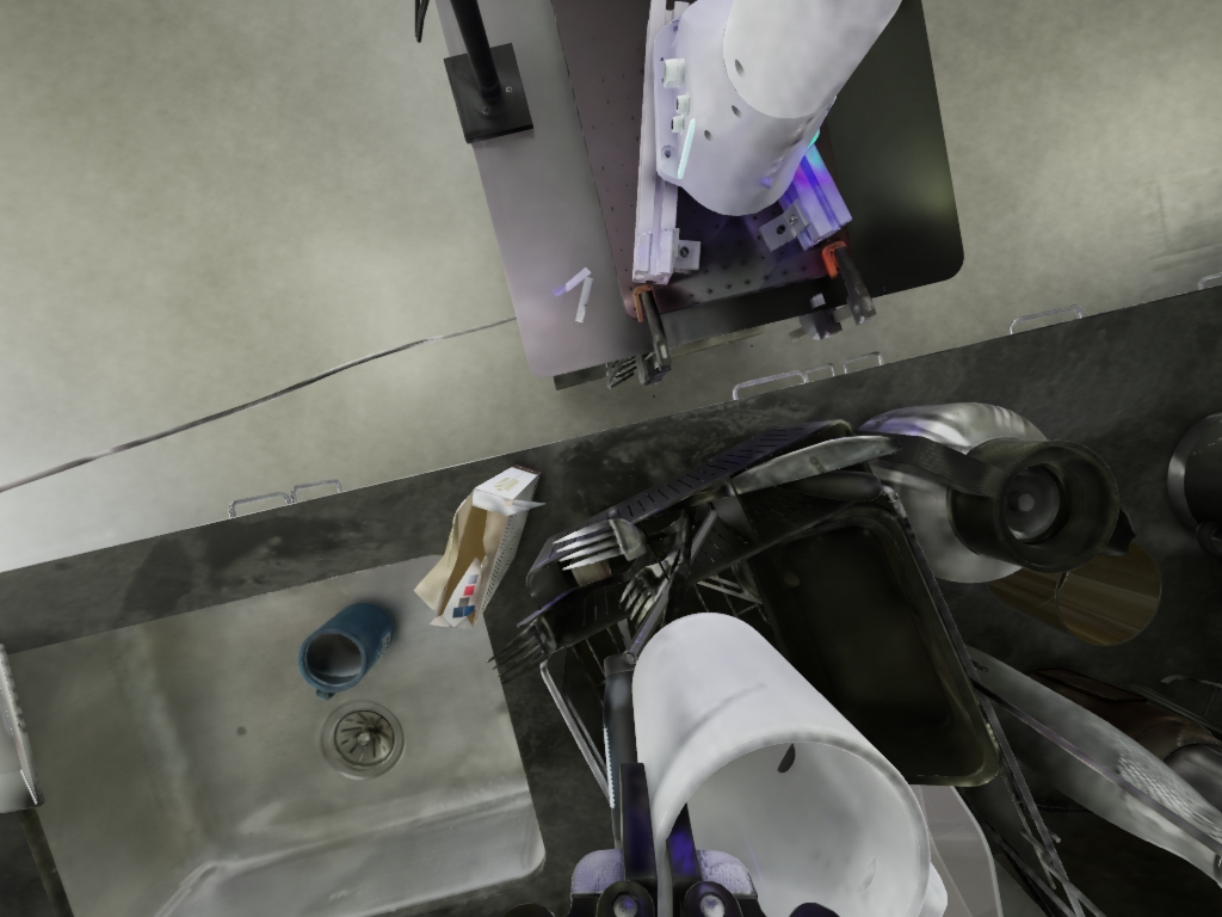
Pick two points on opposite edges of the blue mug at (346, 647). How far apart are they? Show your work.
True size ≈ 8.1 cm
Opposite edges: (326, 622), (366, 673)
Size in the image = √((366 - 326)² + (673 - 622)²) = 65 px
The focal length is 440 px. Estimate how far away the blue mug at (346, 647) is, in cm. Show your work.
Distance = focal length × true size / size in the image = 440 × 8.1 / 65 = 54.8 cm
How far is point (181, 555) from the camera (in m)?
0.46
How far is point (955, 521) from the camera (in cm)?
35.9
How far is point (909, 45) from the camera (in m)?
0.57
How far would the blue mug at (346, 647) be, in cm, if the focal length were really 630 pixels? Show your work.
Distance = focal length × true size / size in the image = 630 × 8.1 / 65 = 78.5 cm
